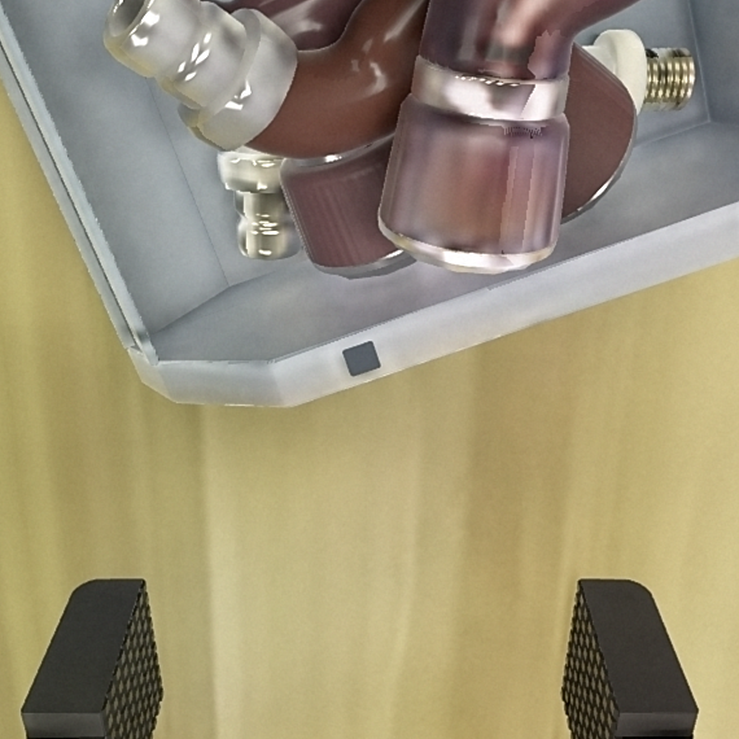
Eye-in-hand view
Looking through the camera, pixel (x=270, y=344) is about 19 centimetres away.
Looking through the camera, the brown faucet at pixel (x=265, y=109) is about 15 centimetres away.
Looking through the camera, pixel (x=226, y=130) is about 16 centimetres away.
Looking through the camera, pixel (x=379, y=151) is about 19 centimetres away.
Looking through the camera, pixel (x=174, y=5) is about 14 centimetres away.
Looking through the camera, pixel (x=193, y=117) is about 16 centimetres away.
